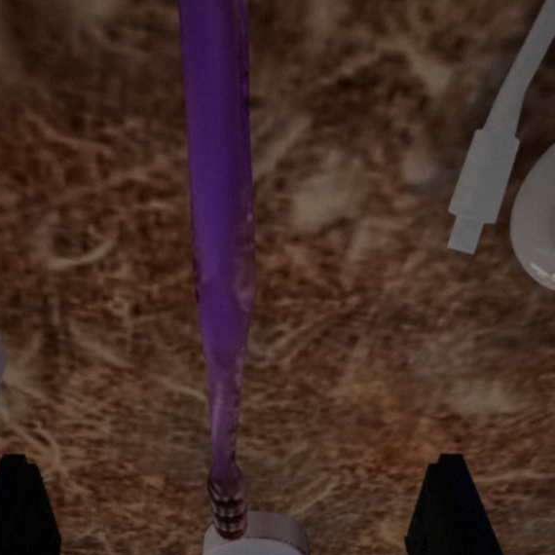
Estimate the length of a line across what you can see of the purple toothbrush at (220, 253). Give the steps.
Actual size ≈ 1.4 cm
Edges: (192, 254), (254, 253)
Apparent size = √((254 − 192)² + (254 − 253)²) = 62 px
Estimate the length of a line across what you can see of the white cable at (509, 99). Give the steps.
Actual size ≈ 4.8 cm
Edges: (460, 251), (541, 6)
Apparent size = √((541 − 460)² + (251 − 6)²) = 258 px
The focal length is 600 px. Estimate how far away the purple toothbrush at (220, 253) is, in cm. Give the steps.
Depth = focal length × actual size ÷ apparent size = 600 × 1.4 ÷ 62 = 13.5 cm
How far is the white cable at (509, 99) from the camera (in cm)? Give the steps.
Depth = focal length × actual size ÷ apparent size = 600 × 4.8 ÷ 258 = 11.2 cm
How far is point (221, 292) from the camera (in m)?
0.140
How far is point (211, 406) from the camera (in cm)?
16.6
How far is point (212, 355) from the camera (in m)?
0.154
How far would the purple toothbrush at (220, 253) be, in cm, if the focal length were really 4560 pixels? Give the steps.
Depth = focal length × actual size ÷ apparent size = 4560 × 1.4 ÷ 62 = 103.0 cm
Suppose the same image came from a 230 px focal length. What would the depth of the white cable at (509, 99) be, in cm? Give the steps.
Depth = focal length × actual size ÷ apparent size = 230 × 4.8 ÷ 258 = 4.3 cm
